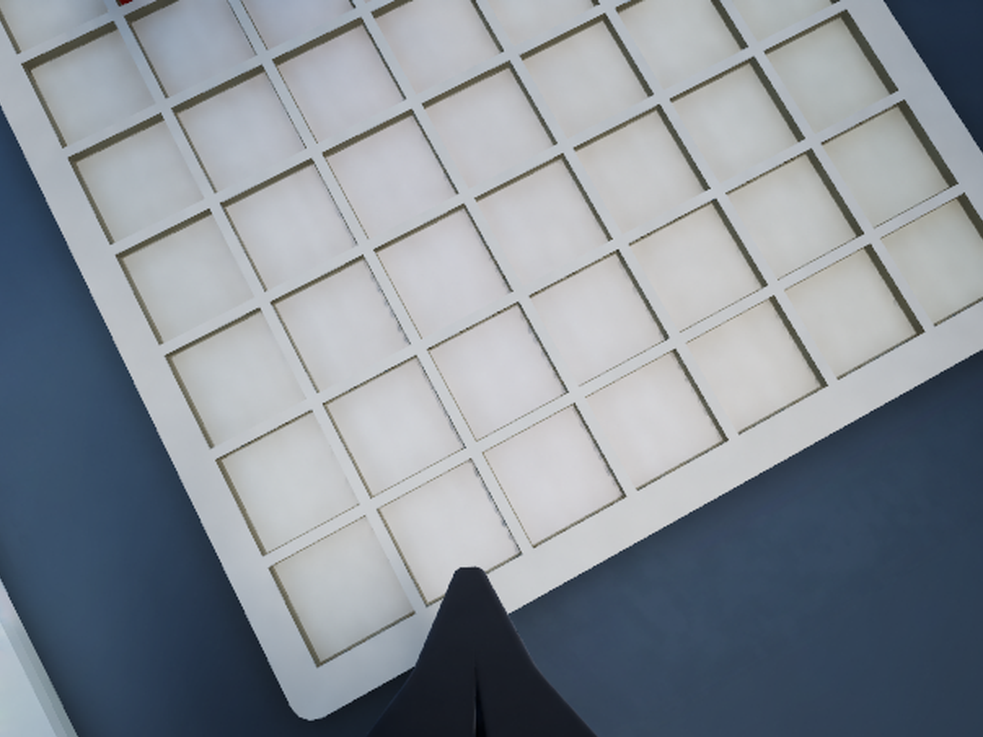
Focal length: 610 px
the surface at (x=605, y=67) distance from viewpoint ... 163 millimeters.
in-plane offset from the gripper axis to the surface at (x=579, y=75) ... 32 millimeters to the right, then 83 millimeters up.
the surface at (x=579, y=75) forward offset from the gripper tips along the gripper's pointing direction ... 101 millimeters.
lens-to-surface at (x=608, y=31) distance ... 164 millimeters.
